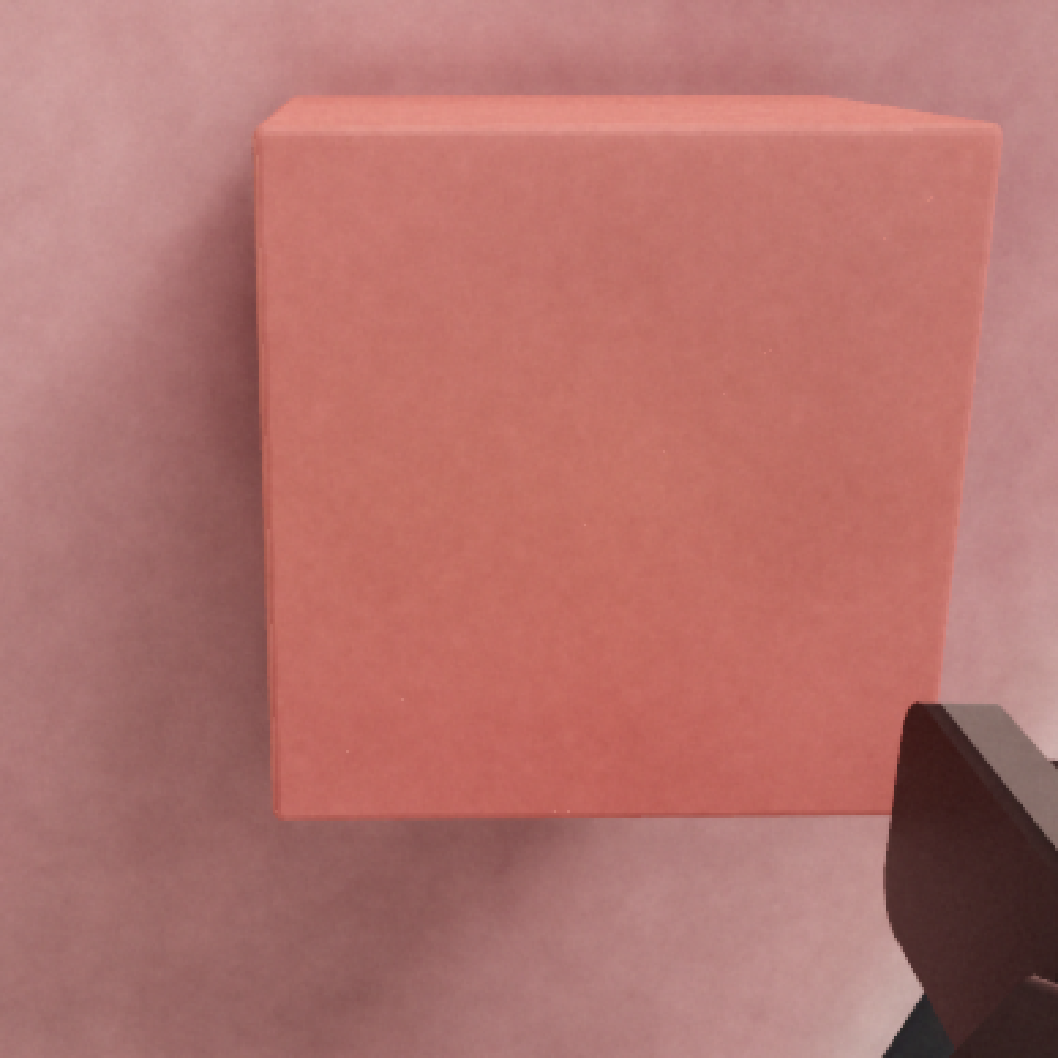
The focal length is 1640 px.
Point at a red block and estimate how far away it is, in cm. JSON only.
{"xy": [554, 571], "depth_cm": 16.9}
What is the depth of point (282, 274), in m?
0.159
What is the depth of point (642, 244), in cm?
15.8
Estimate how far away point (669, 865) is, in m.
0.255
